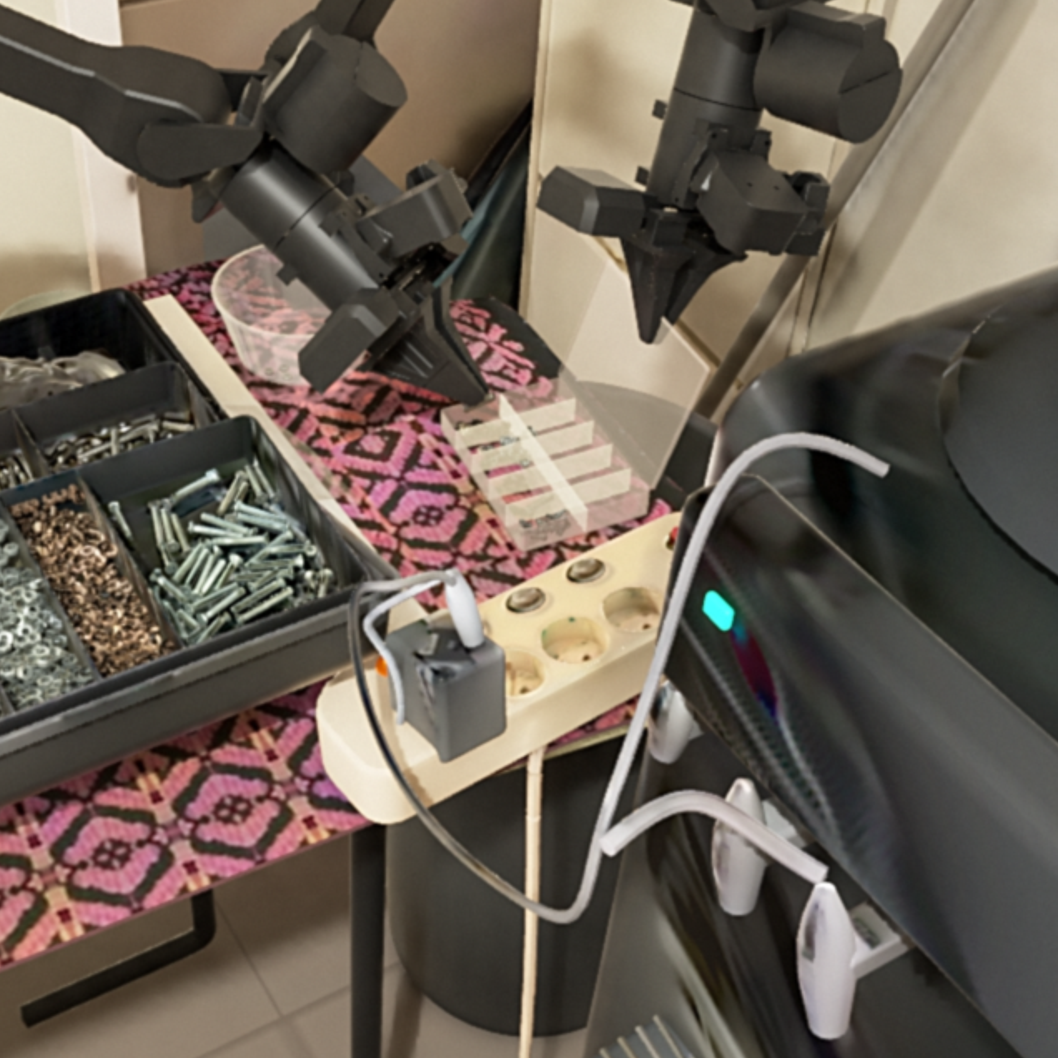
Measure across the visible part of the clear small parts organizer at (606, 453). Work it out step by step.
Actual size: about 16.1 cm
Edges: (493, 508), (680, 335)
Size in pixels = sqrt((680 - 493)^2 + (508 - 335)^2) = 255 px
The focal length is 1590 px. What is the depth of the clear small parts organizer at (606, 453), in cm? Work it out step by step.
Distance from the camera = focal length * actual size / size in pixels = 1590 * 16.1 / 255 = 100.4 cm
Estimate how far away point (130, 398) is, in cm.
97.1
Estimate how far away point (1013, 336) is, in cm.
67.6
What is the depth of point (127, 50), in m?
0.944
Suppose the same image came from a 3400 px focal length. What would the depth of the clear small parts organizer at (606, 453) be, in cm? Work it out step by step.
Distance from the camera = focal length * actual size / size in pixels = 3400 * 16.1 / 255 = 214.7 cm
